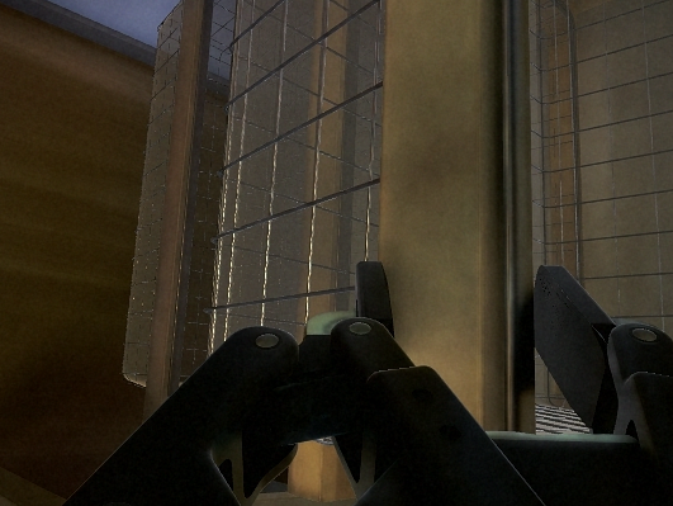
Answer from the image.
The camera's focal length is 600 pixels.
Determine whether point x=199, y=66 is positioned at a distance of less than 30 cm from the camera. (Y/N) N
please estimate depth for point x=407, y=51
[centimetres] 17.3 cm
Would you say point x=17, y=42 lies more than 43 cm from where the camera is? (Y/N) Y
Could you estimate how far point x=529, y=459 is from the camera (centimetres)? 8.8 cm
